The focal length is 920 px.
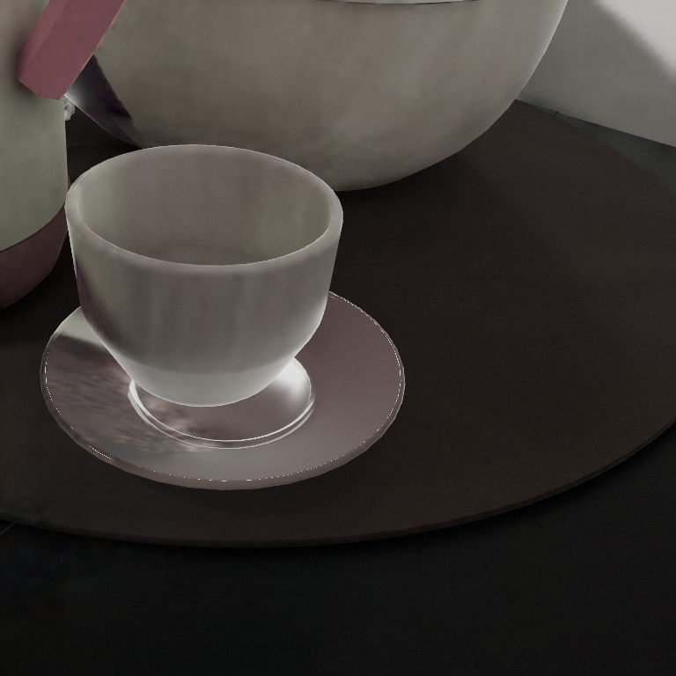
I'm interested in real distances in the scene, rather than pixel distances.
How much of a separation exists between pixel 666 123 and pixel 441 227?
173 mm

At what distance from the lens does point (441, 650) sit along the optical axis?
0.197 m

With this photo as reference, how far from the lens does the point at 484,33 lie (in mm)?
304

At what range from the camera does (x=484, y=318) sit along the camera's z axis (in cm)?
30.0

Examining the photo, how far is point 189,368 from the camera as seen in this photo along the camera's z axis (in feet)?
0.713

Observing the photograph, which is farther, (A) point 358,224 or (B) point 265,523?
(A) point 358,224

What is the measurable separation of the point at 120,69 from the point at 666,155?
0.863ft

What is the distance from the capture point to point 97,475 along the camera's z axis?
224 millimetres

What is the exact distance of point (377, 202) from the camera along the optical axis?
36.3cm

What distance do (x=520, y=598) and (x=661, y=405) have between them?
90 mm

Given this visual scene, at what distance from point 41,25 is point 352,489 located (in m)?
0.140

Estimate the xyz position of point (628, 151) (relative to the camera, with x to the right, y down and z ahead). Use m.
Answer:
(0.140, -0.090, 0.444)

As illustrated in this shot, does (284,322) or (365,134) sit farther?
(365,134)

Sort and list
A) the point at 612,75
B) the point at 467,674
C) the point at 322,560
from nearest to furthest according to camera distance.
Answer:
the point at 467,674, the point at 322,560, the point at 612,75

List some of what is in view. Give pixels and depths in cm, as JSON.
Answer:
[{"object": "cup", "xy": [258, 255], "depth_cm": 26.5}]

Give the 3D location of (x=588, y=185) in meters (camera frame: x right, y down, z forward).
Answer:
(0.108, -0.066, 0.397)

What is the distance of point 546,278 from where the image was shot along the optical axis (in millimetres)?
326

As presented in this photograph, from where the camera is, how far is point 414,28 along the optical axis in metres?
0.293
